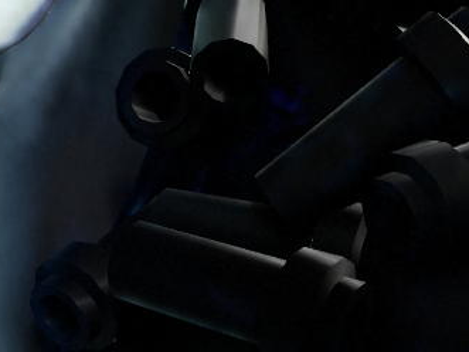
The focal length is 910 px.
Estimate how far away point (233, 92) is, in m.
0.21
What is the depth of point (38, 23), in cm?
18.8
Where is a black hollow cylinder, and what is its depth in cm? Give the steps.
Pixel: (217, 80)
Edges: (191, 57), (269, 57)
Size in the image = 269 - 191 = 78 px
Real size ≈ 1.7 cm
Distance = focal length · real size / size in the image = 910 · 1.7 / 78 = 19.8 cm
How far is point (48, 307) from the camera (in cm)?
21.3
